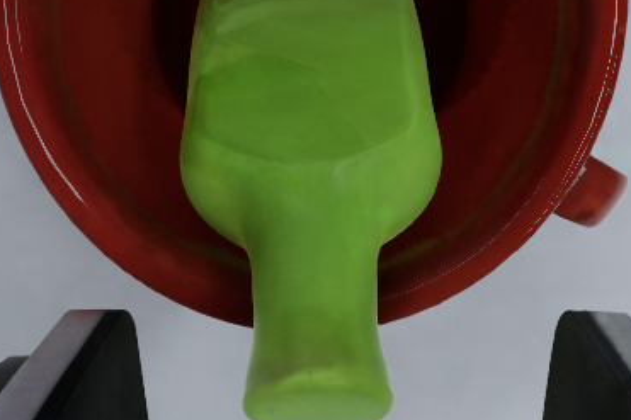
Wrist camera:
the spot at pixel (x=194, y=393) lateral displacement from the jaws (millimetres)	44 to the left
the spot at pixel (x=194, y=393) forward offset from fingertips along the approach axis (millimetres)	111
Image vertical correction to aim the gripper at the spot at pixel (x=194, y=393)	down
